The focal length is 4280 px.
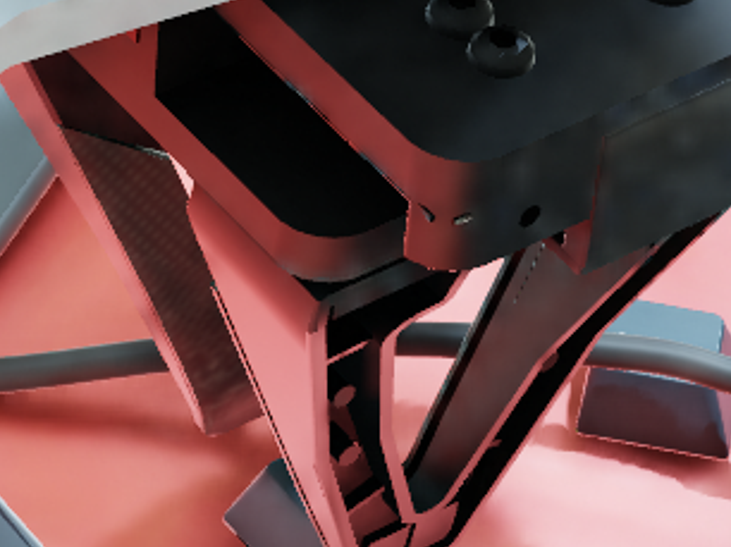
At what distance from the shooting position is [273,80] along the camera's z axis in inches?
15.77

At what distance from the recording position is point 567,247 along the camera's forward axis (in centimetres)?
38.4

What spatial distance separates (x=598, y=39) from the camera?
377 mm

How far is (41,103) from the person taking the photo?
43.1 cm

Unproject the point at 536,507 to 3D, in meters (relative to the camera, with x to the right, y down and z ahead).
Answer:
(0.019, 0.027, 0.486)

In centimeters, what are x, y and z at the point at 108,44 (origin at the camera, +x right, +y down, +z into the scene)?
(-2.4, -2.1, 40.1)

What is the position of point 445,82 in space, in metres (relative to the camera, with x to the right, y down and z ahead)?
(0.007, -0.017, 0.371)

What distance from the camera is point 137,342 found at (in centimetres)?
48.9

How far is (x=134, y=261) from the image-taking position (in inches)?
17.69

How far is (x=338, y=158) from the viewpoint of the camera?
0.39 m

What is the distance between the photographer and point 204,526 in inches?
18.87

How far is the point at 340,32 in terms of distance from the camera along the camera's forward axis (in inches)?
14.76

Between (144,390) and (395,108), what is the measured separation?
0.13 metres

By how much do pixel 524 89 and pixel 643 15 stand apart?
0.61 inches
